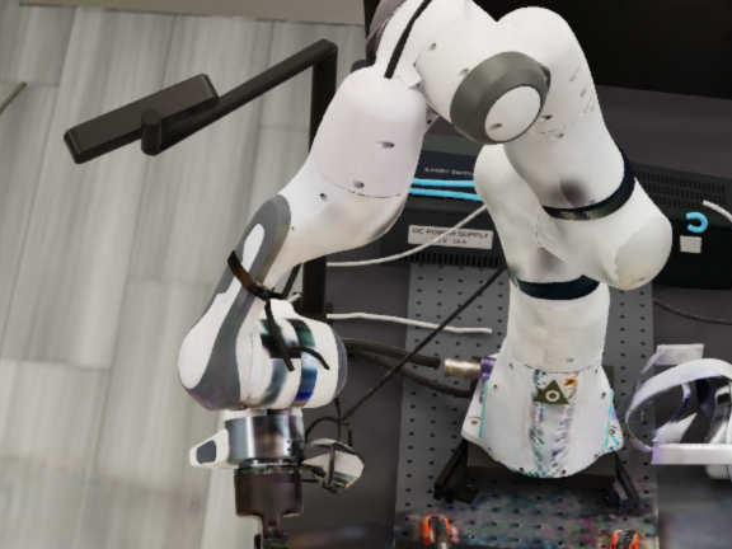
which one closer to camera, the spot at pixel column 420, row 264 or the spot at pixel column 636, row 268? The spot at pixel column 636, row 268 is nearer.
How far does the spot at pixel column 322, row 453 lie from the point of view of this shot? I'd say 4.32 m.
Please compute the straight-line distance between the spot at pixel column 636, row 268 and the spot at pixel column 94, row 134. Close to 0.61 m.
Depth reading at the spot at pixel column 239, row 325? Close to 3.87 m.
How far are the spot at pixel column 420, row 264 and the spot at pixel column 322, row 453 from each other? That's roughly 0.38 m.
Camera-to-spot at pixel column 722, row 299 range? I'd estimate 4.59 m.
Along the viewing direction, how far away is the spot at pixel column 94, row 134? About 4.02 m.
